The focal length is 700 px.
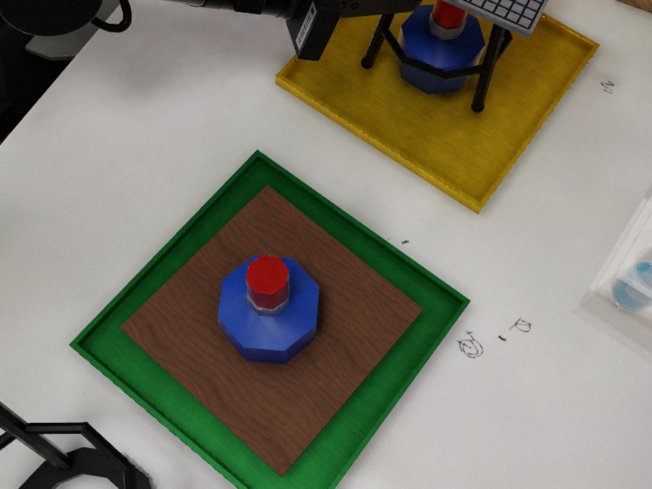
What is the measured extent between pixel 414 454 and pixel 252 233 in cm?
19.3

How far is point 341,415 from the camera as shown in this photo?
18.36 inches

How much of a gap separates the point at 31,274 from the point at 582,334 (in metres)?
0.399

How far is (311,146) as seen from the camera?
21.84 inches

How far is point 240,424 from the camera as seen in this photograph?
0.456 meters

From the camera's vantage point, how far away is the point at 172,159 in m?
0.544

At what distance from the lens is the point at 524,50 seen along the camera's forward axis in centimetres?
59.8

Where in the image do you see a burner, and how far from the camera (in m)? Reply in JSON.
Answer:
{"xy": [259, 327], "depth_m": 0.441}

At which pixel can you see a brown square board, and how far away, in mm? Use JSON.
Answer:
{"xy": [199, 352], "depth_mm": 474}

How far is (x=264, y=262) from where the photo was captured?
41.3 cm

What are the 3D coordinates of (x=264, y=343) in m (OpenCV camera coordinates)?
(-0.039, 0.063, 0.442)

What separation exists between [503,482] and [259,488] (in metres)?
0.160

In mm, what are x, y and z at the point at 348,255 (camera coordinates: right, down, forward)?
(16, 8, 508)

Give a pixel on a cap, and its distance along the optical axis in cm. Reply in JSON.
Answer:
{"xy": [267, 286], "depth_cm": 40.7}

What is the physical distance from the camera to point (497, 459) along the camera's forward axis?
46.4 centimetres

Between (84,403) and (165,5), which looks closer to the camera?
(84,403)

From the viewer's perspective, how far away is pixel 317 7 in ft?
1.434

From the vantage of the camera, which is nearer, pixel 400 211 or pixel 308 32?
pixel 308 32

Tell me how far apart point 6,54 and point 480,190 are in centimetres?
45.1

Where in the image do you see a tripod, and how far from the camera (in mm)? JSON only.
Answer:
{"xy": [493, 46], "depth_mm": 504}

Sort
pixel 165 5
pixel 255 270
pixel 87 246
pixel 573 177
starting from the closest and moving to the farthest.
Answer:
pixel 255 270 < pixel 87 246 < pixel 573 177 < pixel 165 5
